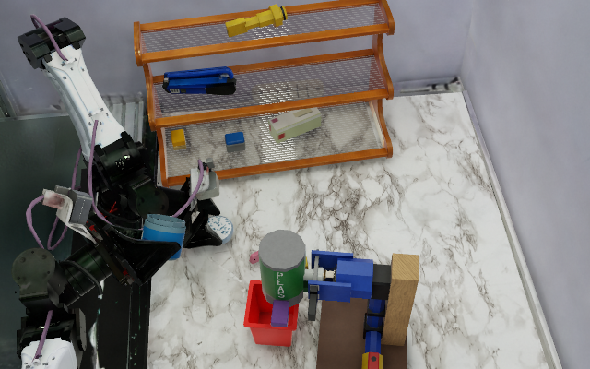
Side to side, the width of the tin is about 0.07 m.
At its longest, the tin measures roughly 0.12 m.
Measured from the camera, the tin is 1.07 m away.
